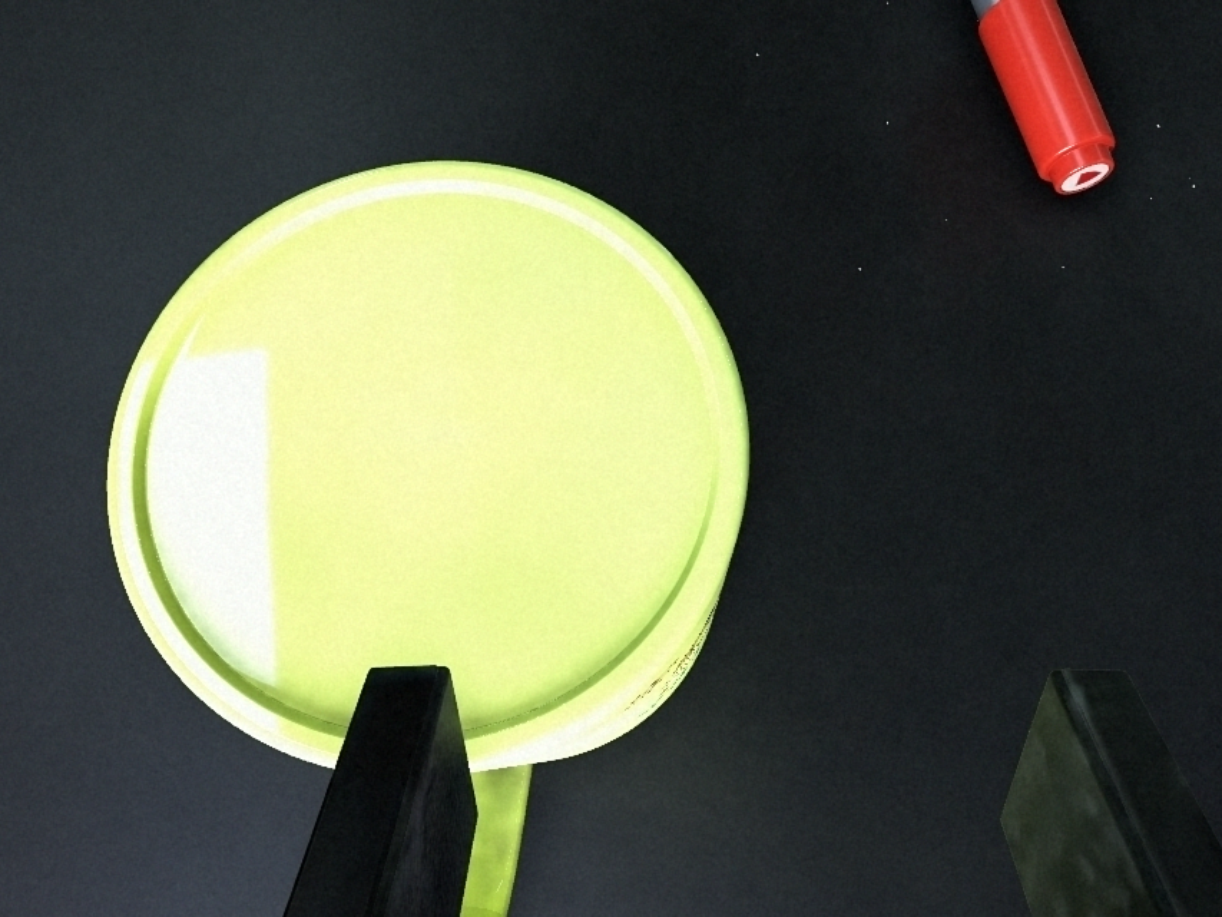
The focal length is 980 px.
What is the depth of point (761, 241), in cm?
24.0
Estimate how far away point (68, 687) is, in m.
0.211
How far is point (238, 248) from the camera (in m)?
0.134
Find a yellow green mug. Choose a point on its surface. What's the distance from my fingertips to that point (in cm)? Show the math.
Where the fingertips would meet: at (742, 712), depth ~ 9.3 cm
Yellow green mug: at (350, 360), depth ~ 13.1 cm
Ahead = object depth - fingertip depth = 13.1 - 9.3 = 3.8 cm
Right of the fingertips ~ -5.0 cm
Down from the fingertips ~ -3.7 cm
Distance = sqrt(ahead**2 + right**2 + down**2) = sqrt(3.8**2 + (-5.0)**2 + (-3.7)**2) = 7.3 cm
